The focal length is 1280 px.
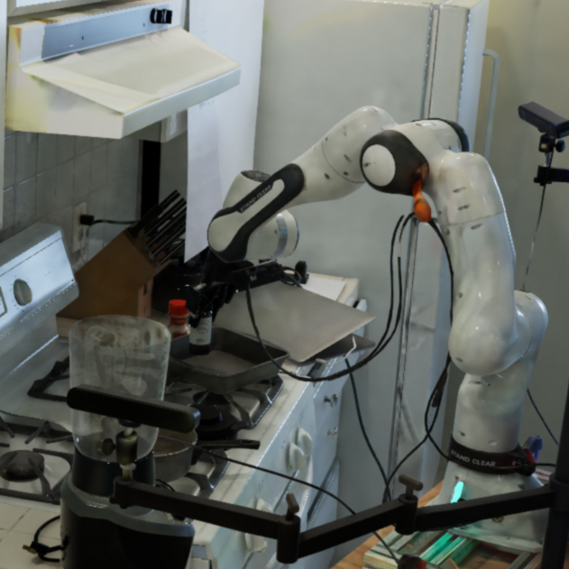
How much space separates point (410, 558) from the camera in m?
1.971

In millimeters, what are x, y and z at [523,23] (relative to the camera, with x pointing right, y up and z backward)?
(754, 822, -4028)

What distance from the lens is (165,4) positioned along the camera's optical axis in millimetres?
2444

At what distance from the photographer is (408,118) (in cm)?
327.6

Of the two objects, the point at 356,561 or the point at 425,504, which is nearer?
the point at 356,561

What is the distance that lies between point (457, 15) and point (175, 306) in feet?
3.556

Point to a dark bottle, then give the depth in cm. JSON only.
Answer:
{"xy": [197, 347], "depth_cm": 260.4}

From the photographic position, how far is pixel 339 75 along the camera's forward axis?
3285 millimetres

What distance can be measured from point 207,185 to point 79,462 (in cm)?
116.8

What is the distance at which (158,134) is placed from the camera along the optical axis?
104.03 inches

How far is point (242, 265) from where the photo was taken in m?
2.493

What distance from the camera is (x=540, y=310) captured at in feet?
7.032

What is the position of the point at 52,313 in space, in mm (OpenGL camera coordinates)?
(-475, -59, -2625)

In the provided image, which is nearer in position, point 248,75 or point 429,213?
point 429,213

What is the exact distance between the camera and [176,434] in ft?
7.307

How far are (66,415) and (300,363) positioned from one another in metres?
0.547

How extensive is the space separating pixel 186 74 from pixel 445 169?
1.665 feet

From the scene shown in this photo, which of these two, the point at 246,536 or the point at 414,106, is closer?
the point at 246,536
